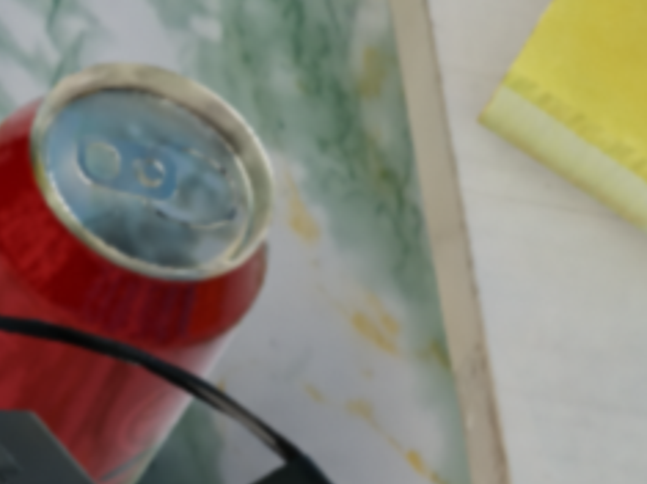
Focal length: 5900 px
Query: Looking at this photo, is point (425, 419) or point (260, 424) farther from where the picture was taken?
Result: point (425, 419)
Query: How much is the distance from point (609, 174) to point (367, 383)? Measure in feet. Number only.
Result: 0.3
Query: How far does the camera sit from point (367, 383)? Measure in feet. Number only.
Result: 4.5
Query: Checking: how far is point (185, 149) from my camera right now? Measure in feet. Number only.
Result: 4.0
Query: So how far away from us is point (609, 174) in this picture? Measure in feet. Number only.
Result: 4.4
Query: distance point (260, 424) and point (185, 149)
Measure in feet. Number only.
Result: 0.7
Query: From the camera, how far is point (560, 408)? Measure in feet. Number only.
Result: 4.2
